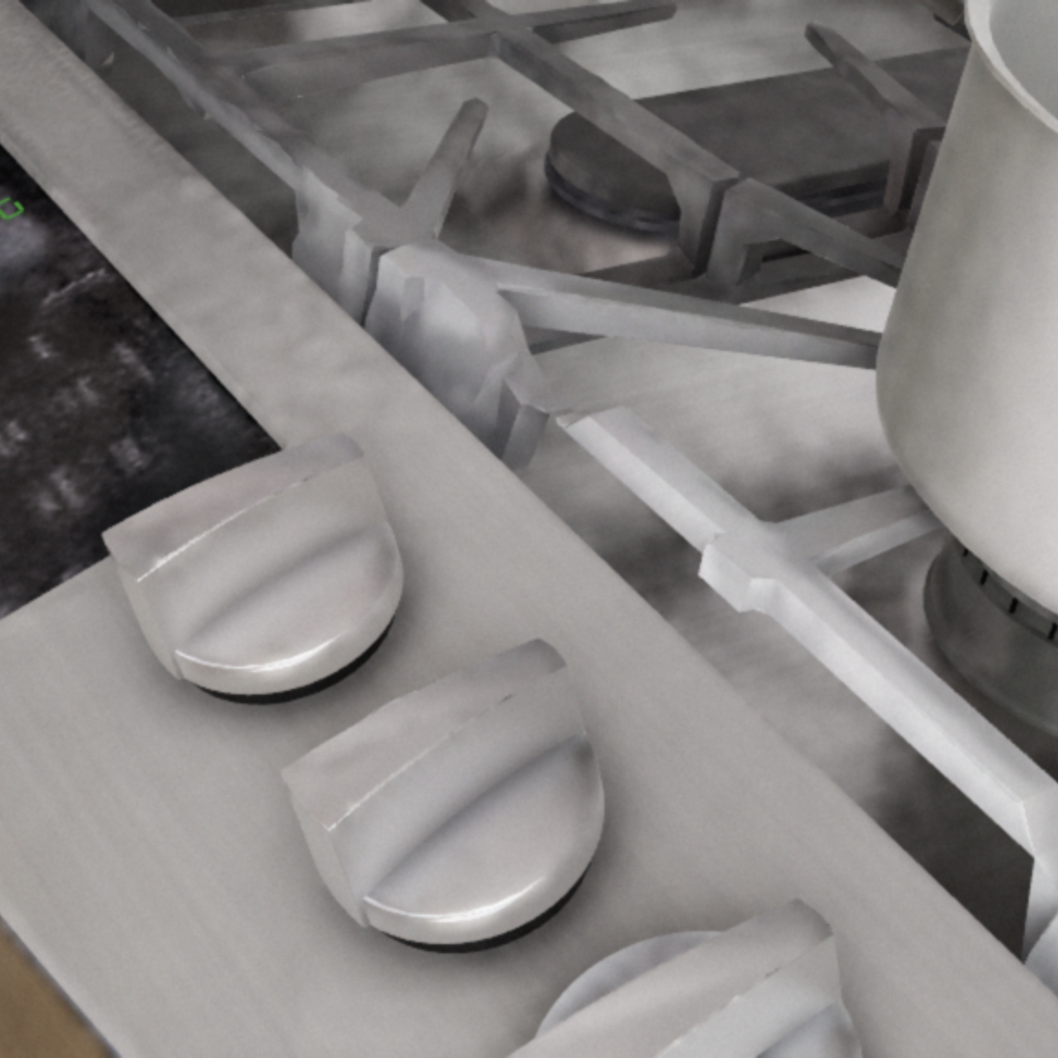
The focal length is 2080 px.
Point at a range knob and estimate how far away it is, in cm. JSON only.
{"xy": [467, 858], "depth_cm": 35.1}
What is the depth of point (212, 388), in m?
0.481
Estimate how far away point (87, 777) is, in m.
0.404
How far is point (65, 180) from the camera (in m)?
0.542
